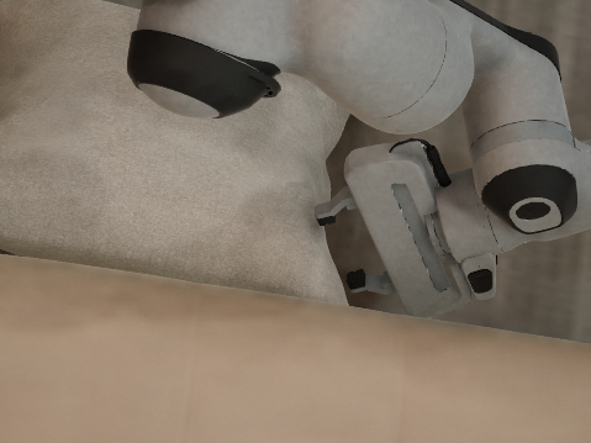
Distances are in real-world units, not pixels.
the spot at pixel (438, 35) / the spot at pixel (275, 417) distance = 0.4 m
the spot at pixel (54, 84) / the spot at pixel (385, 191) distance = 0.4 m
the spot at pixel (137, 362) / the spot at pixel (458, 310) distance = 0.6 m
depth at the spot at pixel (278, 372) = 1.6 m
the spot at pixel (137, 362) z-depth = 1.6 m
distant one of the spot at pixel (275, 417), the spot at pixel (458, 310) = The spot at pixel (458, 310)
